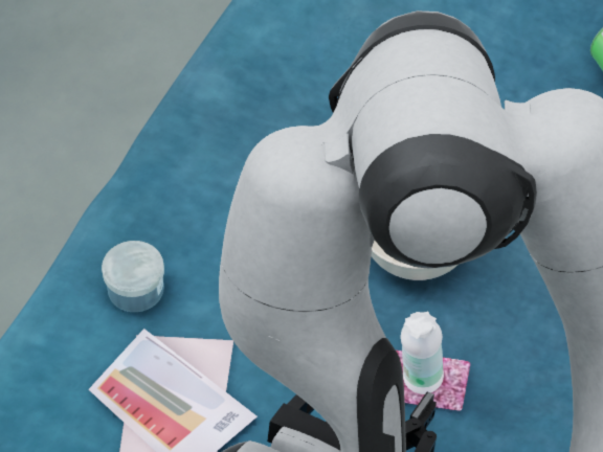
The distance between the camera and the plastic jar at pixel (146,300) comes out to 2.50 m.
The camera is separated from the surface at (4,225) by 3.47 m.
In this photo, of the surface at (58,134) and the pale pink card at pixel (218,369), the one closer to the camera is the pale pink card at pixel (218,369).
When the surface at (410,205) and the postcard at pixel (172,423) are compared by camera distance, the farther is the postcard at pixel (172,423).
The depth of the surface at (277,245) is 1.88 m.
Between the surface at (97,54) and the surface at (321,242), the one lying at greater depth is the surface at (97,54).
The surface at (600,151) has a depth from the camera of 1.85 m.
